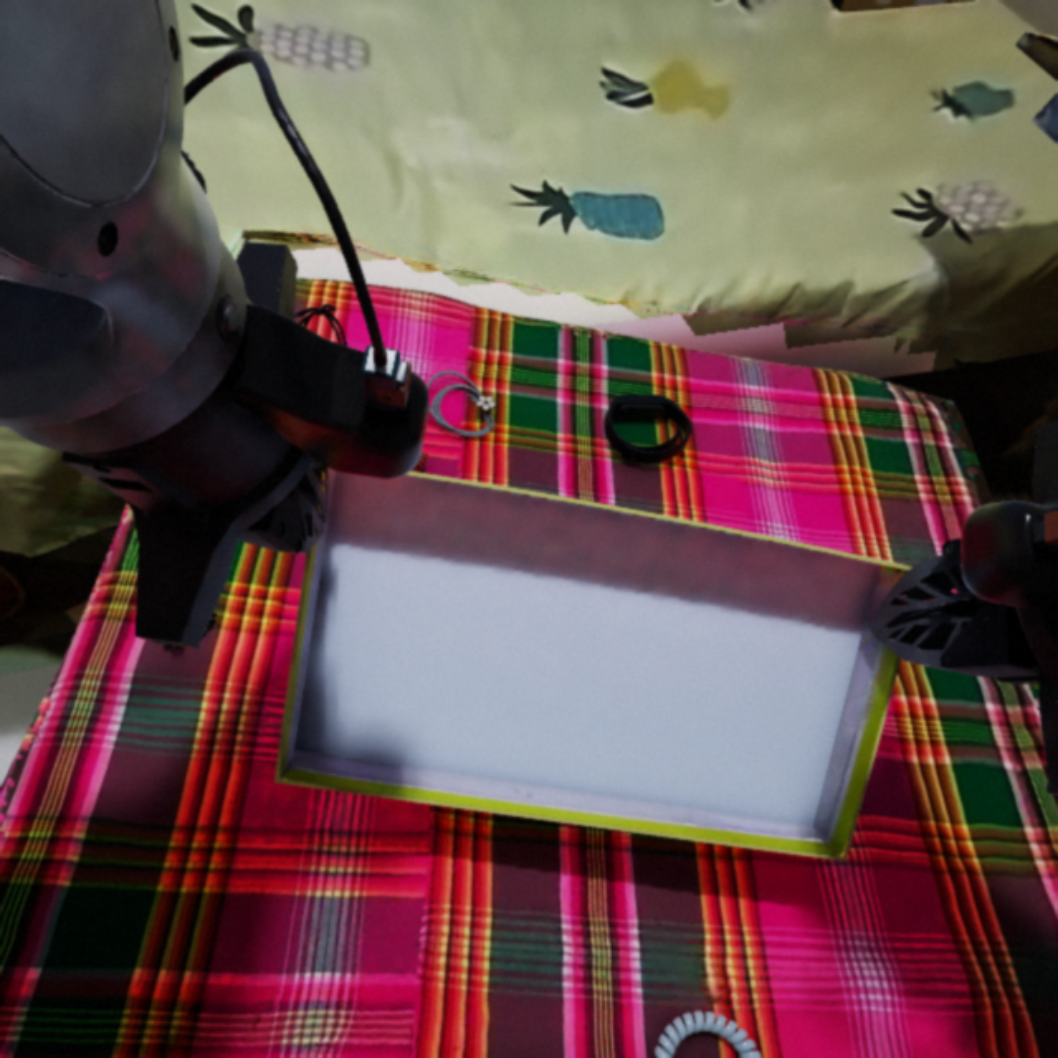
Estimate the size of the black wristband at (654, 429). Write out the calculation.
True size ≈ 6.7 cm
Edge pixels: (605, 429), (690, 429)
Apparent size = 690 - 605 = 85 px
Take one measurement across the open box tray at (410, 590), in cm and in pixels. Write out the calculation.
True size ≈ 30.0 cm
Edge pixels: (296, 620), (889, 703)
Apparent size = sqrt((889 - 296)^2 + (703 - 620)^2) = 599 px
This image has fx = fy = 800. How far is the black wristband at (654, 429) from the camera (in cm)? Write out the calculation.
Distance from the camera = focal length * true size / apparent size = 800 * 6.7 / 85 = 63.1 cm
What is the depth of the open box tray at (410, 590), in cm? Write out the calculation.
Distance from the camera = focal length * true size / apparent size = 800 * 30.0 / 599 = 40.1 cm
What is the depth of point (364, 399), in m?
0.231
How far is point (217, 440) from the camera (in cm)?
22.8
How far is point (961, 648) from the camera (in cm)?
33.6
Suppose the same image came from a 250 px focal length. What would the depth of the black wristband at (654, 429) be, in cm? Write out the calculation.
Distance from the camera = focal length * true size / apparent size = 250 * 6.7 / 85 = 19.7 cm
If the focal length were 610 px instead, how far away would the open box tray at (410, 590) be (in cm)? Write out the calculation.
Distance from the camera = focal length * true size / apparent size = 610 * 30.0 / 599 = 30.6 cm
